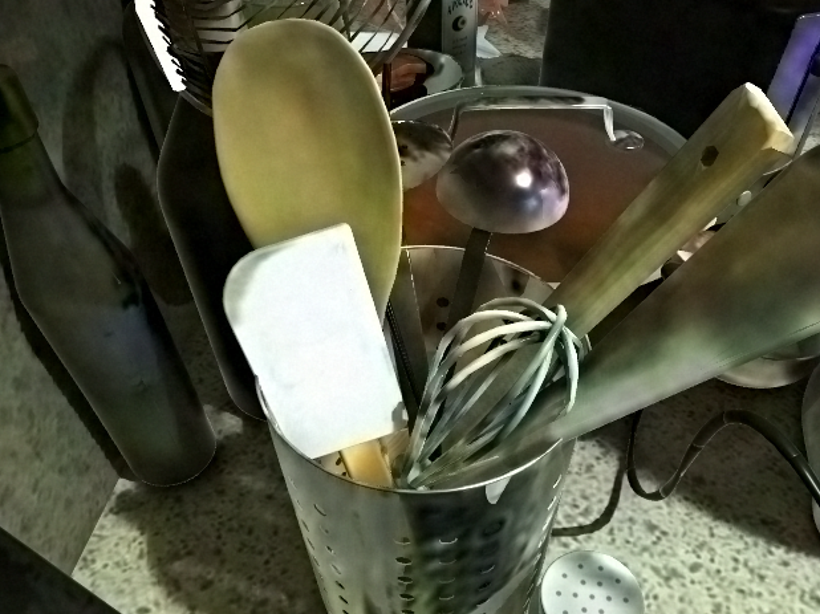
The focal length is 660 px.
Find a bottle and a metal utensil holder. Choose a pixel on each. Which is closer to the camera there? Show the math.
Bottle: at (117, 336), depth ≈ 31.8 cm
Metal utensil holder: at (519, 528), depth ≈ 23.6 cm
Compare the depths: 23.6 < 31.8
Closer: metal utensil holder
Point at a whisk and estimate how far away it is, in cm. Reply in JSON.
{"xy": [569, 346], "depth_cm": 20.5}
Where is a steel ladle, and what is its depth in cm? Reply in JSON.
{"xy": [508, 165], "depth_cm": 26.2}
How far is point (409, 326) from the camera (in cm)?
28.4
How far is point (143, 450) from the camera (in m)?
0.38
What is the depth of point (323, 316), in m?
0.22
